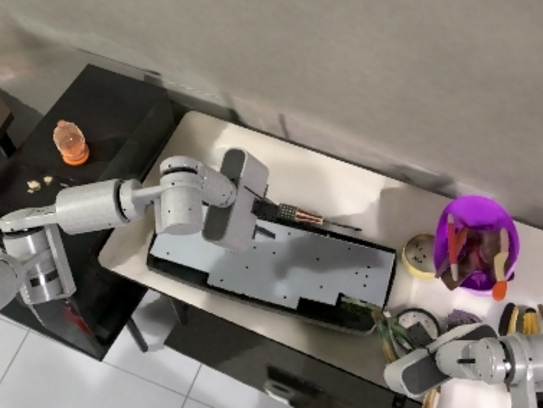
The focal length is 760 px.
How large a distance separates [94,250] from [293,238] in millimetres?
412

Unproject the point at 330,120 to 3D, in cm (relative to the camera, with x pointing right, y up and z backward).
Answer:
(11.5, 16.3, -149.1)

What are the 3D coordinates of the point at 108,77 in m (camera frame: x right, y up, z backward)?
(-0.330, 0.257, -1.519)

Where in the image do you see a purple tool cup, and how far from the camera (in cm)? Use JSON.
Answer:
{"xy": [461, 228], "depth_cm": 139.8}

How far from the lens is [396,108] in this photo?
137.4 centimetres

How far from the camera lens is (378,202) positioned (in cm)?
150.5

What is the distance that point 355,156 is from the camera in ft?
5.140

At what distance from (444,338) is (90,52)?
3.205 feet

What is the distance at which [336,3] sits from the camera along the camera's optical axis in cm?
120.5

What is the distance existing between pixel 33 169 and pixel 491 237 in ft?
2.811

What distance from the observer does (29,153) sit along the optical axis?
4.722ft

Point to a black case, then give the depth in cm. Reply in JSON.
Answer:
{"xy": [360, 310], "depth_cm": 138.2}

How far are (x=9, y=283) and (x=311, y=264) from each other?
58.2cm

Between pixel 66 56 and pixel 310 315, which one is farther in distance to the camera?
pixel 66 56

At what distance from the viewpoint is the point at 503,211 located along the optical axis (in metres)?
1.368

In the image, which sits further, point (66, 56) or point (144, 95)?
point (66, 56)

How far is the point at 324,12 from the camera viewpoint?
1.233 m

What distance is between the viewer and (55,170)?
1420mm

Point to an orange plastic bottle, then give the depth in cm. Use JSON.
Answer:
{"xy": [69, 143], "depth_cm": 135.9}

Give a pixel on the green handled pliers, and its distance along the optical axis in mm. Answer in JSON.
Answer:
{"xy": [382, 329], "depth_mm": 1308}

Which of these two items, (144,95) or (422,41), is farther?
(144,95)
